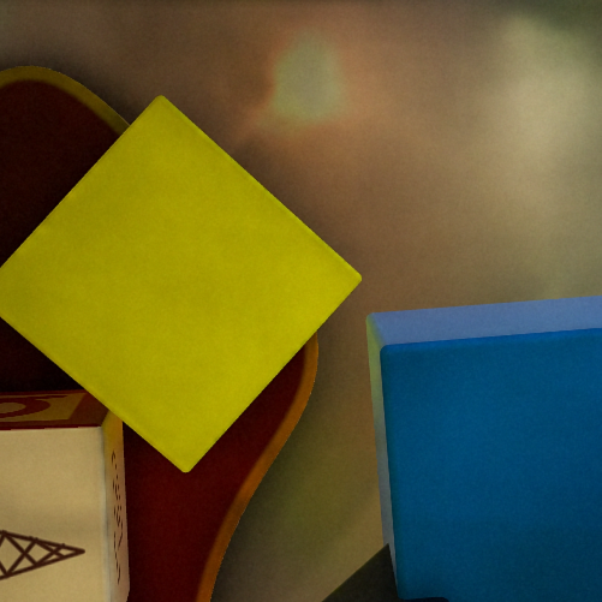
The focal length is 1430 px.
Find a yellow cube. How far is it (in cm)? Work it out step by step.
Location: (216, 307)
Endpoints: (67, 193), (272, 379)
Apparent size = sqrt((272 - 67)^2 + (379 - 193)^2) = 277 px
Physical size: about 2.9 cm
Depth = focal length * physical size / apparent size = 1430 * 2.9 / 277 = 15.0 cm
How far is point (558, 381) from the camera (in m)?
0.088
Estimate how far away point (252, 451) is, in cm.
18.9
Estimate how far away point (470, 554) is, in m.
0.089
